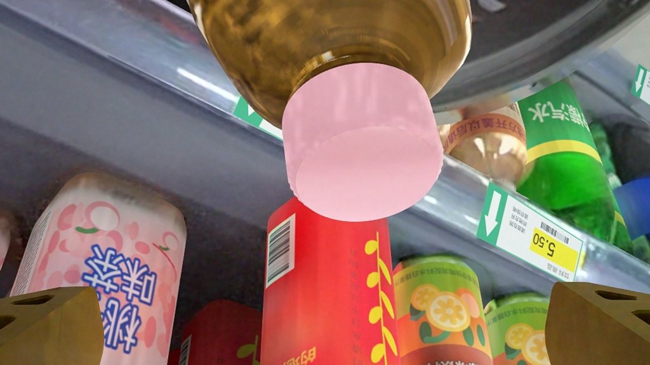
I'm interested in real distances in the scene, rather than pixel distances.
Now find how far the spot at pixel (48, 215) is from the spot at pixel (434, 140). 32.2cm
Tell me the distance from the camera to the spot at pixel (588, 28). 53.0cm
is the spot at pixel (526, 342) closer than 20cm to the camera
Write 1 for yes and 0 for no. 0
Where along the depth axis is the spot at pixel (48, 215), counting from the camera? 43.5cm
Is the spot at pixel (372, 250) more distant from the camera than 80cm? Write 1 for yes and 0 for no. 0
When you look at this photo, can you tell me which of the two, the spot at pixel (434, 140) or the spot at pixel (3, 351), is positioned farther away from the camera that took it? the spot at pixel (434, 140)
